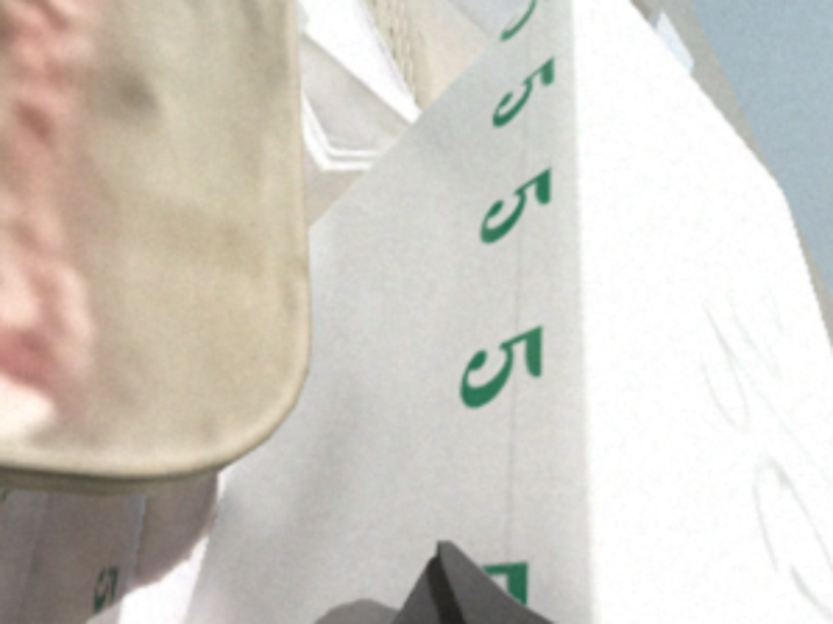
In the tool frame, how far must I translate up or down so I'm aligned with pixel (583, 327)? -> Up 38 mm
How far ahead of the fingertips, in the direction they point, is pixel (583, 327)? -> Around 28 mm
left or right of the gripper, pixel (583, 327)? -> Right
